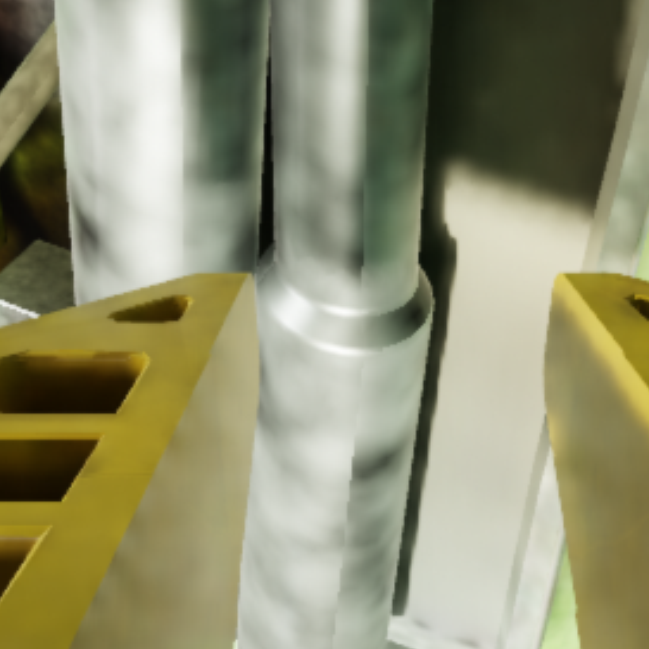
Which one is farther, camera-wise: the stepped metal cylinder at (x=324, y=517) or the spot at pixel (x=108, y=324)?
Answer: the stepped metal cylinder at (x=324, y=517)
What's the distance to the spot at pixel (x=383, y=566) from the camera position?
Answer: 168 millimetres
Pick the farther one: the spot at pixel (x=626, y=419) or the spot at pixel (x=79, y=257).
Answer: the spot at pixel (x=79, y=257)
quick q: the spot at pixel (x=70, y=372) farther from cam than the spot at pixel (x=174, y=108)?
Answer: no
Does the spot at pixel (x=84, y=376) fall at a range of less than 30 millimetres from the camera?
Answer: no
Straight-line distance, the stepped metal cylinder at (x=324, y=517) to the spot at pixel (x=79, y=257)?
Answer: 49 millimetres
